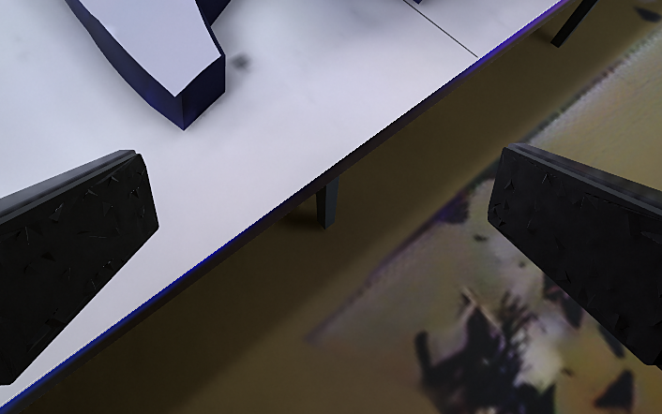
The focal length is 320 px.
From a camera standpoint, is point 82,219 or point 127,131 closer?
point 82,219

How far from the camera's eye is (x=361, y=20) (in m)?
0.253

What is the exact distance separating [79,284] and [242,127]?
0.168 metres

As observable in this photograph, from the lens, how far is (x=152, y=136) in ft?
0.687

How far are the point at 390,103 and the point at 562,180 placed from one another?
0.560 feet

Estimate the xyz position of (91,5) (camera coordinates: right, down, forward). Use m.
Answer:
(-0.160, -0.135, 0.214)

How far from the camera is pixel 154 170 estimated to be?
0.657 feet

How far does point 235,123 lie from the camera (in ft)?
0.705

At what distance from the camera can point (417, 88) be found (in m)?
0.229

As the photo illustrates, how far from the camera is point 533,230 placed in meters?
0.076

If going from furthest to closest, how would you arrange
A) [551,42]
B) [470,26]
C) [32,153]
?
1. [551,42]
2. [470,26]
3. [32,153]

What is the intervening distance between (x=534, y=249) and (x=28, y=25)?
35.6 centimetres

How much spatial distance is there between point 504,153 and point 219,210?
0.155m

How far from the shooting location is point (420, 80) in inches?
9.15

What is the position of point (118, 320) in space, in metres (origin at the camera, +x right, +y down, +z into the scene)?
(-0.112, 0.060, 0.167)

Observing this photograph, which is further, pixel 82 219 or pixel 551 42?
pixel 551 42

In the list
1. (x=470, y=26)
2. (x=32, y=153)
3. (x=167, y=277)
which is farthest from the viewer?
(x=470, y=26)

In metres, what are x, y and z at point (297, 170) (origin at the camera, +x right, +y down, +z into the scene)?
(-0.021, -0.023, 0.203)

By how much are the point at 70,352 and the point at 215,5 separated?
0.797 ft

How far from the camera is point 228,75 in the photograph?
9.05 inches

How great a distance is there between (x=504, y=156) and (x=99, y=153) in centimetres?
22.7

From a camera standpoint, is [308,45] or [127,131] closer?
[127,131]

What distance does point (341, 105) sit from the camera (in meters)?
0.222
